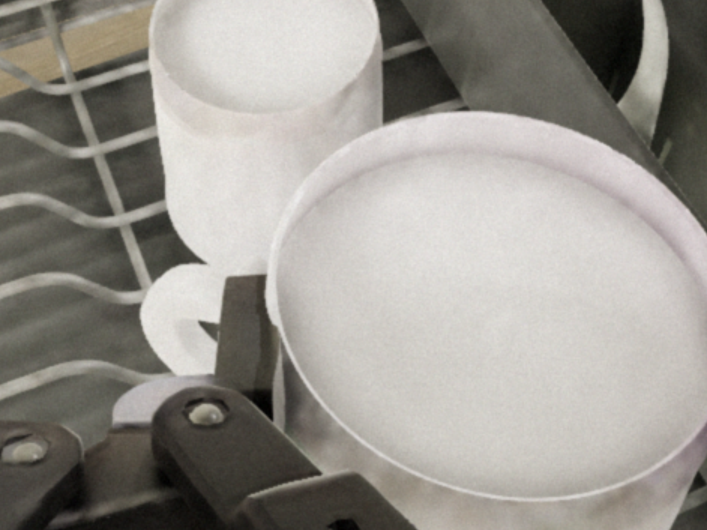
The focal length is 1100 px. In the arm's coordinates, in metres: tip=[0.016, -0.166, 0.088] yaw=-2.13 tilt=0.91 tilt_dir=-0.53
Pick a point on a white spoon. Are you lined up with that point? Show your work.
White spoon: pixel (655, 36)
Spot straight below the gripper: below the picture
Error right in the picture ≈ 0.059 m
Error up in the picture ≈ 0.091 m
Picture right, in the arm's axes = (cos(yaw), sin(yaw)) = (cos(-2.13), sin(-2.13)) = (-0.531, -0.848)
Picture up, in the arm's axes = (-sin(yaw), cos(yaw)) = (0.848, -0.531)
Move = error right × picture right + error up × picture up = 0.059 × (-0.531, -0.848) + 0.091 × (0.848, -0.531) = (0.046, -0.098) m
Goal = tip + move = (0.016, -0.166) + (0.046, -0.098) = (0.062, -0.264) m
Distance to move = √(0.046² + (-0.098)²) = 0.108 m
Lined up (within 0.02 m)? 0.108 ≥ 0.02, so no
